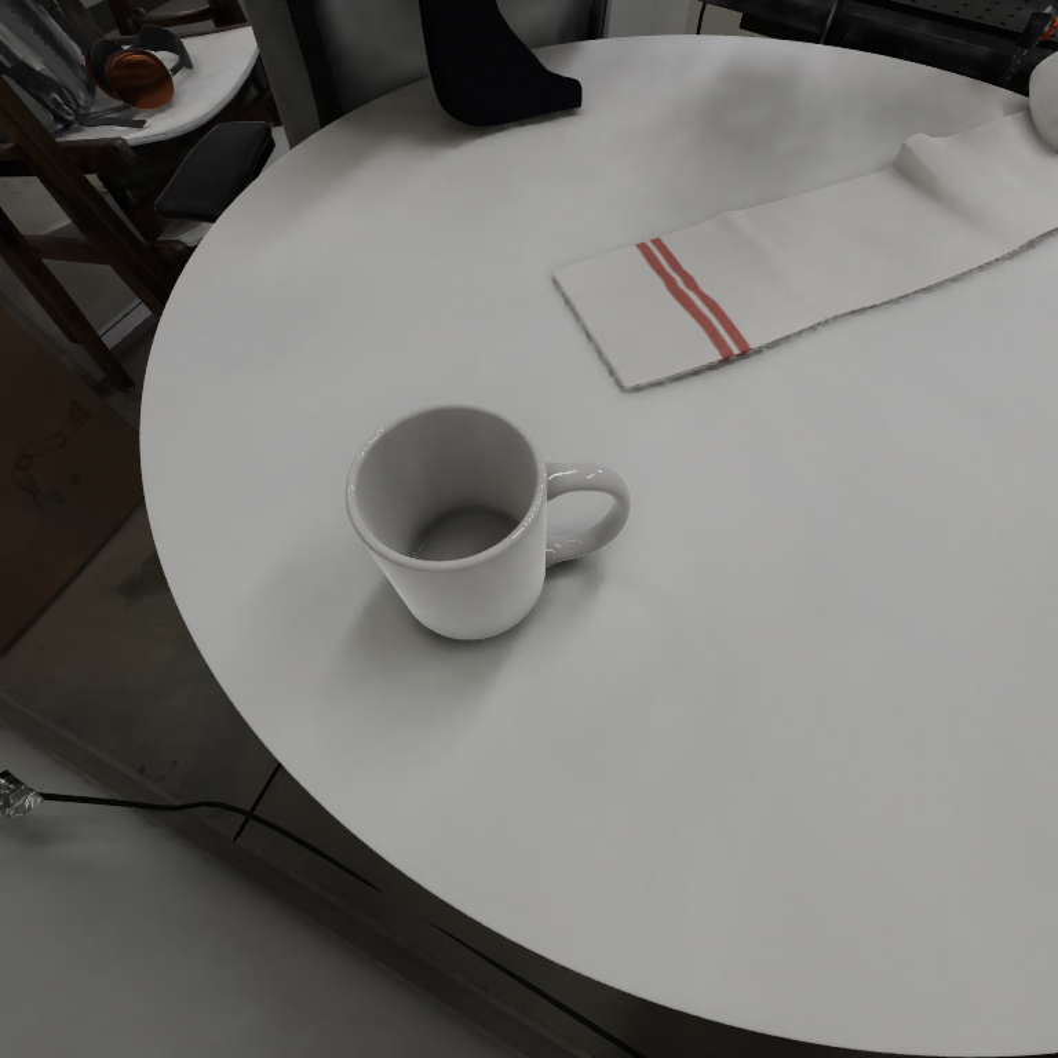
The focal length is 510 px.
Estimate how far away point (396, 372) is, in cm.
36.3
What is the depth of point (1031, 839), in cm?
22.4
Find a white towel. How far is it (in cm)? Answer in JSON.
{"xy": [952, 221], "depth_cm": 42.4}
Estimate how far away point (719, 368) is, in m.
0.359
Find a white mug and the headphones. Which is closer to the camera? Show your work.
White mug: at (455, 569), depth ≈ 18.6 cm
Headphones: at (150, 86), depth ≈ 87.8 cm
Depths: 18.6 < 87.8
Closer to the camera: white mug
